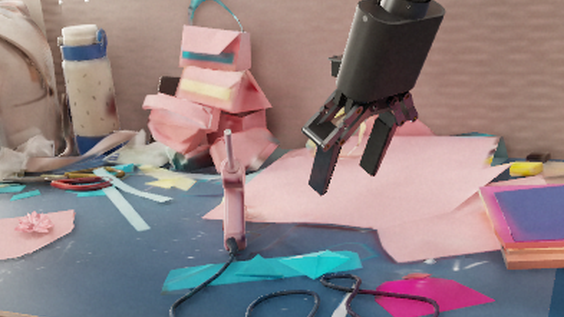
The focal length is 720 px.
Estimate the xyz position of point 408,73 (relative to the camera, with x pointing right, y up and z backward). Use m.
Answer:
(0.116, 0.077, -0.663)

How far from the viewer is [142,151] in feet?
3.94

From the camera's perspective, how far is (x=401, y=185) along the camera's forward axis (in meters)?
0.96

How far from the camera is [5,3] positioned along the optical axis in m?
1.26

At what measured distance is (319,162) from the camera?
2.309 ft

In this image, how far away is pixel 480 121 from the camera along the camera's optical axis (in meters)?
1.06

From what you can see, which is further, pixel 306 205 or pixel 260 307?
pixel 306 205

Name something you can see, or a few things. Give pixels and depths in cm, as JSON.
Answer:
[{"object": "pink paper bag", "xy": [217, 86], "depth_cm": 112.2}]

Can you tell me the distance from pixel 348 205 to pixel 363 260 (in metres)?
0.16

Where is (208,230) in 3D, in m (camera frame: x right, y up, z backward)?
(-0.089, -0.088, -0.885)

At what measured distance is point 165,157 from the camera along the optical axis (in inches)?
46.34

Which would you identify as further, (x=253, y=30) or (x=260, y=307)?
(x=253, y=30)

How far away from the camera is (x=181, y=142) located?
1.12 metres

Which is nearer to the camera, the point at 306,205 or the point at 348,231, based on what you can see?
the point at 348,231

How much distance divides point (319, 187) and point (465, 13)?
17.73 inches

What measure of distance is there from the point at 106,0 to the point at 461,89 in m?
0.63

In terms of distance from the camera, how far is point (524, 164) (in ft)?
3.20

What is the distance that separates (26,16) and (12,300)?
0.71 metres
